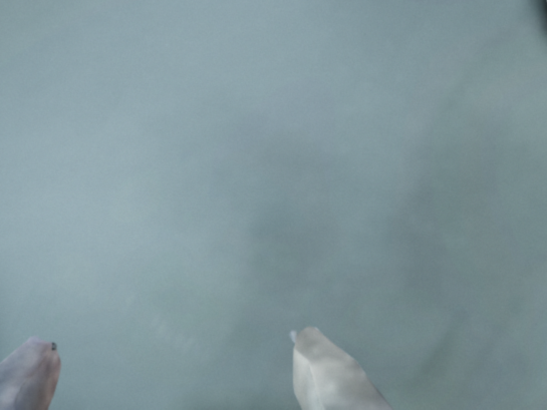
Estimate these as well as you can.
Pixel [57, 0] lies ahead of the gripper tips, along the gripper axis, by 18.9 cm.
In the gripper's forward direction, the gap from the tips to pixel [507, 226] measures 13.5 cm.
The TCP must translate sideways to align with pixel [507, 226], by 16.9 cm right.
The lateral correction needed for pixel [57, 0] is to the left.
